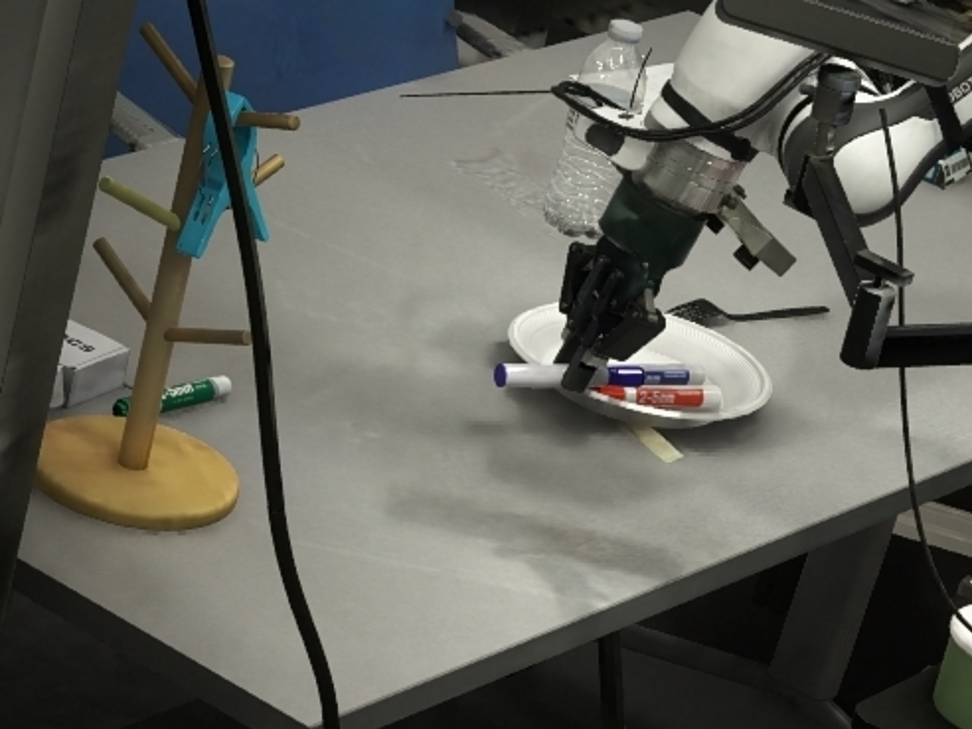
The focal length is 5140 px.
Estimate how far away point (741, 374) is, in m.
4.306
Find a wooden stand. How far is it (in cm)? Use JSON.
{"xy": [190, 490], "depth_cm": 387.3}
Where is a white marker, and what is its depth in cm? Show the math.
Position in the image: (502, 380)
Endpoints: (493, 375), (563, 375)
Apparent span = 563 - 493 = 70 px
Real span: about 5.6 cm
Depth = focal length * real span / apparent span = 5140 * 5.6 / 70 = 411.2 cm
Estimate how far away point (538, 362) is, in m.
4.204
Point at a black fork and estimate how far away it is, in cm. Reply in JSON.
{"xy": [700, 305], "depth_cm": 443.8}
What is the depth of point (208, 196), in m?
3.762
